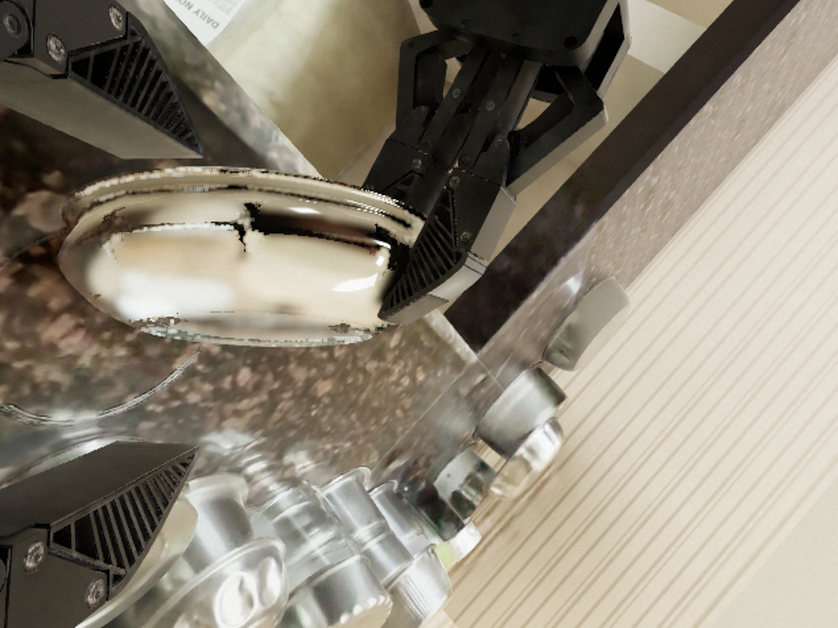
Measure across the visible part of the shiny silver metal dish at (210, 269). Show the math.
Real size ≈ 13.9 cm
Edges: (62, 244), (406, 267)
Size in the image = √((406 − 62)² + (267 − 244)²) = 345 px
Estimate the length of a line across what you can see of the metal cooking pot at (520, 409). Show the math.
Real size ≈ 21.4 cm
Edges: (483, 441), (555, 382)
Size in the image = √((555 − 483)² + (441 − 382)²) = 93 px
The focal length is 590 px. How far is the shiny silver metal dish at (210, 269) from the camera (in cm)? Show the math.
Distance from the camera = focal length × real size / size in the image = 590 × 13.9 / 345 = 23.8 cm
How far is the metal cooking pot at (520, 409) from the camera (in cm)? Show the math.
Distance from the camera = focal length × real size / size in the image = 590 × 21.4 / 93 = 135.8 cm
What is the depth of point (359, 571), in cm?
65.3
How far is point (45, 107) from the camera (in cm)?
13.7
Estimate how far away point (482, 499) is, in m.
1.31
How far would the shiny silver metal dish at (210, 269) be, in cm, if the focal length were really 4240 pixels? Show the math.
Distance from the camera = focal length × real size / size in the image = 4240 × 13.9 / 345 = 170.8 cm
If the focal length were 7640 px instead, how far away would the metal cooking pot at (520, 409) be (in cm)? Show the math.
Distance from the camera = focal length × real size / size in the image = 7640 × 21.4 / 93 = 1758.0 cm
